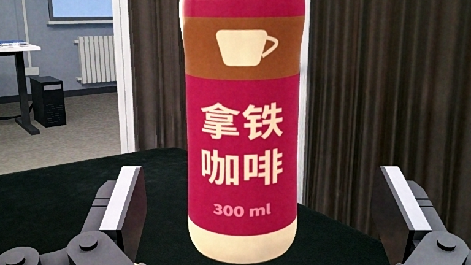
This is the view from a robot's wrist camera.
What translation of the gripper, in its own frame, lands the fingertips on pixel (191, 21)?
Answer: Left by 28 millimeters, up by 45 millimeters and forward by 54 millimeters
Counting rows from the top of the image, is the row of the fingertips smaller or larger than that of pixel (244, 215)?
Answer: Smaller
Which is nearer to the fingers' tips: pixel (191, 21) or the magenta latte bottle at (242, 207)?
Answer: The magenta latte bottle at (242, 207)
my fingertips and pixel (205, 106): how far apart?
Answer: 48 millimeters
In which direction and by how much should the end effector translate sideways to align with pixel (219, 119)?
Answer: Left by 16 millimeters
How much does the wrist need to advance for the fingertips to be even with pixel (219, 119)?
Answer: 37 millimeters
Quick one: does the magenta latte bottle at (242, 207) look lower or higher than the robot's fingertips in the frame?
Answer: Lower
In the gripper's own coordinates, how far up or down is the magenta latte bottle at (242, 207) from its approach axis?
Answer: Down by 34 millimeters
